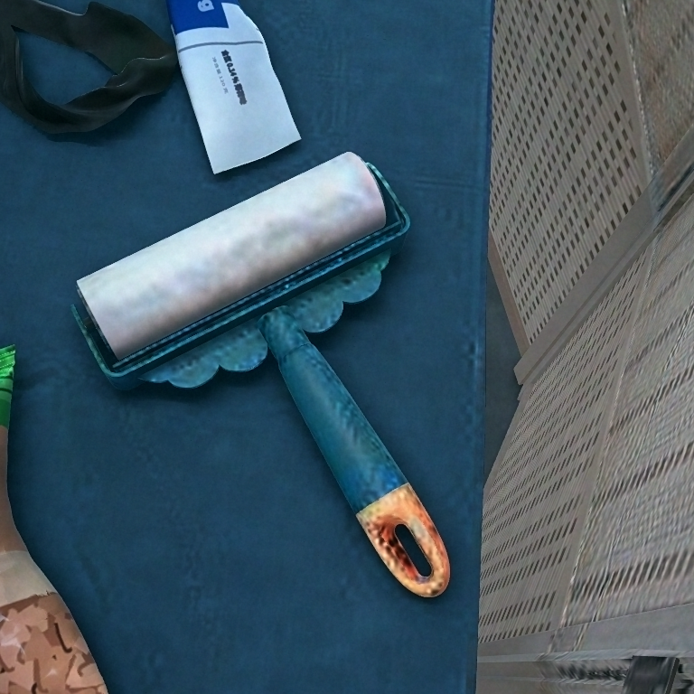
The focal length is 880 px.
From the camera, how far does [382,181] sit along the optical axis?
1.532 feet

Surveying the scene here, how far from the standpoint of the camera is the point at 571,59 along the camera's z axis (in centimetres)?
88.7

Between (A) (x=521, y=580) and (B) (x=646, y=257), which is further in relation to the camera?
(B) (x=646, y=257)

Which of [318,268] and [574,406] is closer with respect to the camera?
[318,268]

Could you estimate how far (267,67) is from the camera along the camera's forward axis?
513 mm

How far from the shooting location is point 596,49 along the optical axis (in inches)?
32.78

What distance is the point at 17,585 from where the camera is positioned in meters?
0.385

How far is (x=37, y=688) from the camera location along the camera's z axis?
0.372 metres

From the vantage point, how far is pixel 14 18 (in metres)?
0.527

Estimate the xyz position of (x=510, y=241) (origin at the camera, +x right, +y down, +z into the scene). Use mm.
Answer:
(219, -141, 1187)

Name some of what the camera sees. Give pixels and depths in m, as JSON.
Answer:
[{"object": "backpack", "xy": [127, 42], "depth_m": 0.530}, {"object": "lint roller", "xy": [350, 213], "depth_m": 0.455}]

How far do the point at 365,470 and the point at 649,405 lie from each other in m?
0.207

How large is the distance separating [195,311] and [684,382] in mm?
264

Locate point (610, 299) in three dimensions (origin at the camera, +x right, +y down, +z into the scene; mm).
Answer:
(257, -46, 864)

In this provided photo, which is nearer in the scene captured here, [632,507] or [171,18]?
[632,507]

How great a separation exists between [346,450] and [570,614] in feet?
0.572

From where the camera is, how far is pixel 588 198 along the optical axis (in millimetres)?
916

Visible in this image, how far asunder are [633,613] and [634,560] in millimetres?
36
